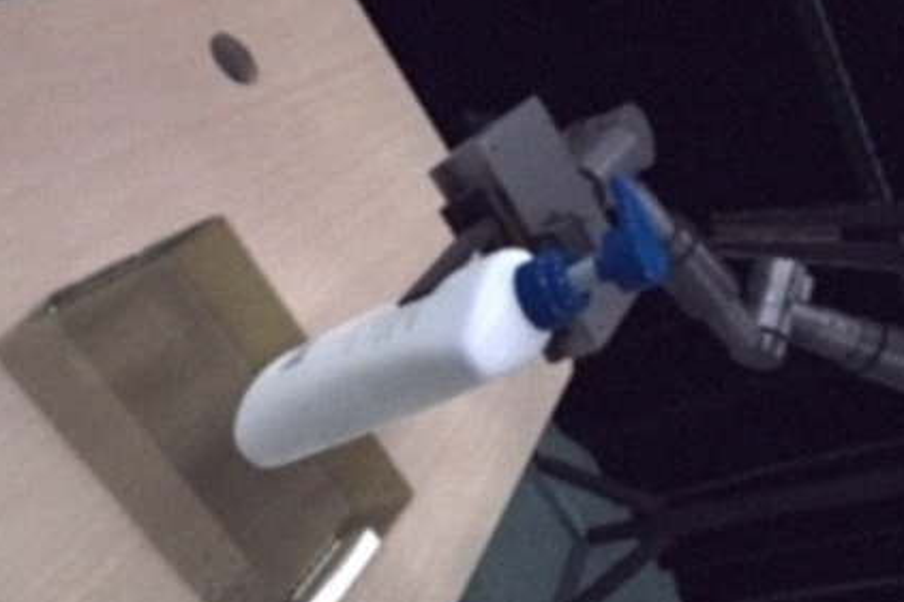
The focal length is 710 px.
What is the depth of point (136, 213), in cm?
52.8
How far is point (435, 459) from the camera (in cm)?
71.3
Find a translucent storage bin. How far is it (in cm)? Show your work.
Pixel: (202, 305)
Edge pixels: (96, 270), (354, 580)
Size in pixels = √((354 - 96)² + (580 - 270)²) = 403 px
Real size ≈ 25.4 cm
Depth = focal length × real size / size in pixels = 710 × 25.4 / 403 = 44.7 cm
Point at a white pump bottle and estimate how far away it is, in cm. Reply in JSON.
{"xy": [412, 360], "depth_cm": 34.4}
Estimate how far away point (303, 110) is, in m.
0.70
